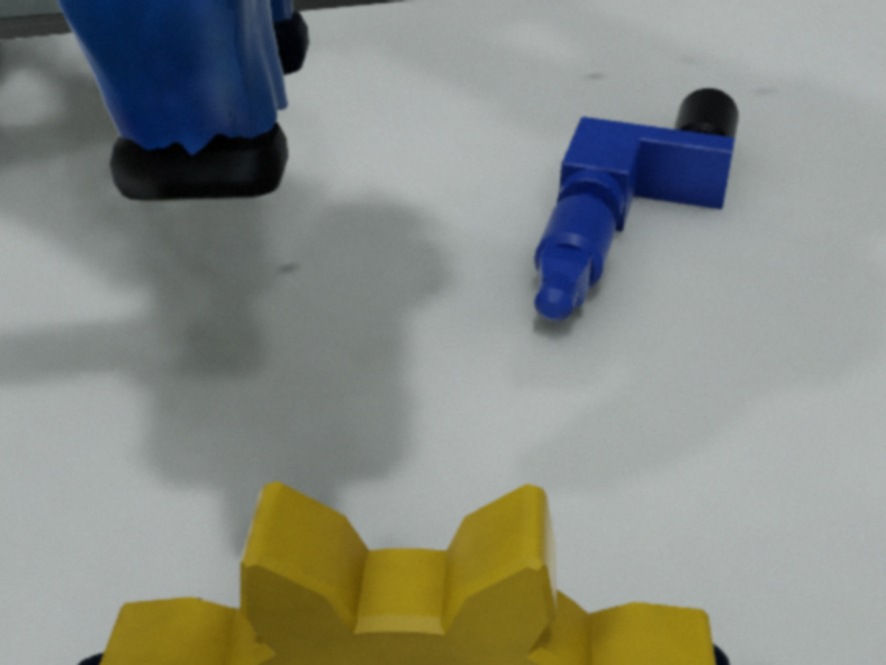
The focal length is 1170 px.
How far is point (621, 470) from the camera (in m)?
0.212
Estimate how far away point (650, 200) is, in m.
0.290
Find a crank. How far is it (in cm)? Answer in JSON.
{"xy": [596, 161], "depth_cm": 27.0}
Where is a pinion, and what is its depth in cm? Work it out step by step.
Position in the image: (339, 639)
Edges: (111, 633), (710, 633)
Apparent size = 710 − 111 = 599 px
Real size ≈ 5.7 cm
Distance from the camera = focal length × real size ÷ apparent size = 1170 × 5.7 ÷ 599 = 11.1 cm
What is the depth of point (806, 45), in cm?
37.3
